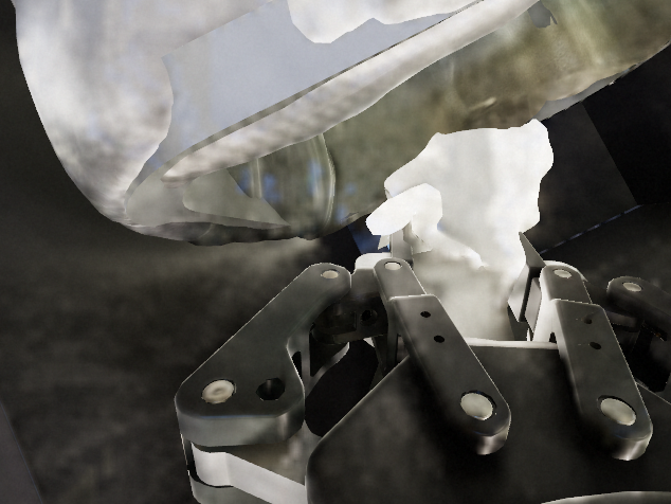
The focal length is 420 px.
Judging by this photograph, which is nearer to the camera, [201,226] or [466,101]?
[201,226]

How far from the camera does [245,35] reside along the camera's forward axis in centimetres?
10.8

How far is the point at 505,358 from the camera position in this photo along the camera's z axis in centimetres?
9.4

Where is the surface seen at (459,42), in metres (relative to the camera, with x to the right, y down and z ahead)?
(0.035, -0.057, 0.107)

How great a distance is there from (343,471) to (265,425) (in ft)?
0.06

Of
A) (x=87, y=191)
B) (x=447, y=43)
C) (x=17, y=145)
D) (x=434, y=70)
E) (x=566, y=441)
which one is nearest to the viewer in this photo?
(x=566, y=441)

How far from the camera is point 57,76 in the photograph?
0.407ft

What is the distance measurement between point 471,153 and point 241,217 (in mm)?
130

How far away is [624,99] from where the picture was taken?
1.600ft

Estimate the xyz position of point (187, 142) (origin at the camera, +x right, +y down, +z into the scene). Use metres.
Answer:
(-0.038, -0.029, 0.112)

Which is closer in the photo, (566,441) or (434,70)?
(566,441)

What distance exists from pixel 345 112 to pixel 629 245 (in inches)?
18.16

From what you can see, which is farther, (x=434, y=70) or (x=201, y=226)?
(x=434, y=70)

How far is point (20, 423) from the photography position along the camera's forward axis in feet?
0.43

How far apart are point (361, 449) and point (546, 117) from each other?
1.540ft

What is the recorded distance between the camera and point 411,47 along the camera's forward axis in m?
0.10

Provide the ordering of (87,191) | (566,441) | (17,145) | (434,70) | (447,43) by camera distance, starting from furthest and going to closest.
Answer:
(434,70) > (17,145) > (87,191) > (447,43) > (566,441)

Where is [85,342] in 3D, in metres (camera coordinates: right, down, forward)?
(-0.086, 0.030, 0.161)

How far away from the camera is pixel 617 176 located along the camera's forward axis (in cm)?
59.7

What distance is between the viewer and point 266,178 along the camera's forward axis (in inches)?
11.55

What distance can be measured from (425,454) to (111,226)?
0.17 metres

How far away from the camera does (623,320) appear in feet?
0.38
